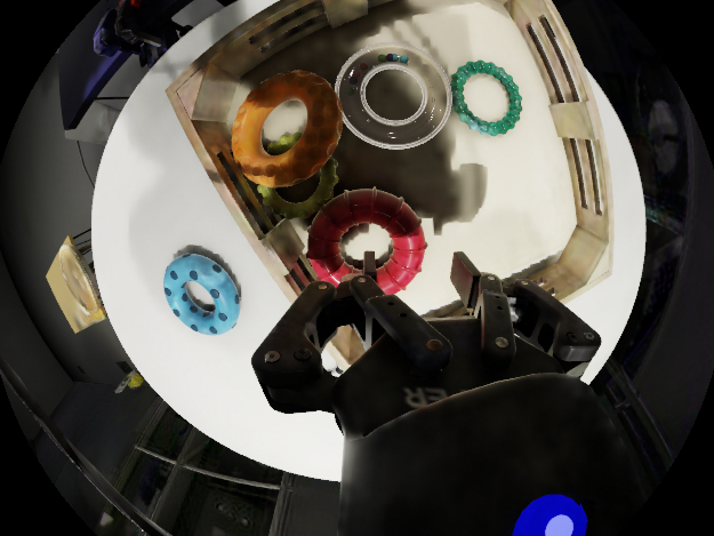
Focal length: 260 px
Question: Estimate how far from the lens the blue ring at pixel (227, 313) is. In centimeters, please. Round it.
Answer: roughly 23 cm

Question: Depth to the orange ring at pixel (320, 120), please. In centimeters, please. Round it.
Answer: roughly 14 cm

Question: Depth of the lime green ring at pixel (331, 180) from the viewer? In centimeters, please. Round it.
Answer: roughly 17 cm

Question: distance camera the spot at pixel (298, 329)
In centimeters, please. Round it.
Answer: roughly 9 cm

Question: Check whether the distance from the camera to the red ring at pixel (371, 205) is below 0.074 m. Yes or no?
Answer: no

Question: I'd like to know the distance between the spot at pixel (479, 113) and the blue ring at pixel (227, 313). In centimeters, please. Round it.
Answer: roughly 29 cm

